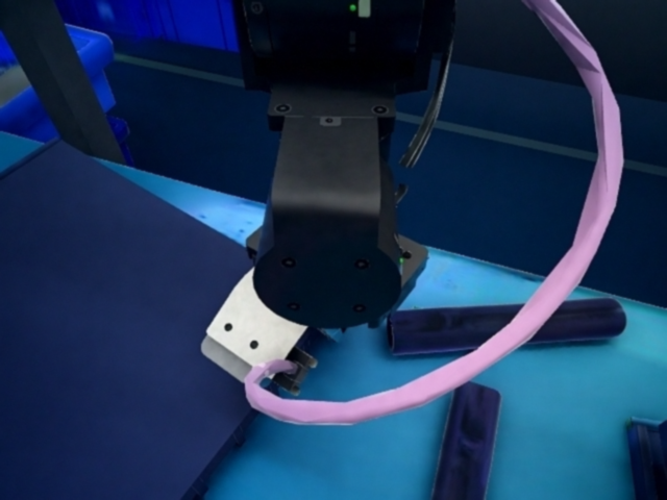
the dark purple tube at x=477, y=418 camera range:
0.326 m
the surface at x=100, y=472 vs the surface at x=107, y=114 farther:
the surface at x=107, y=114
the surface at x=476, y=438 depth from viewpoint:
0.318 m
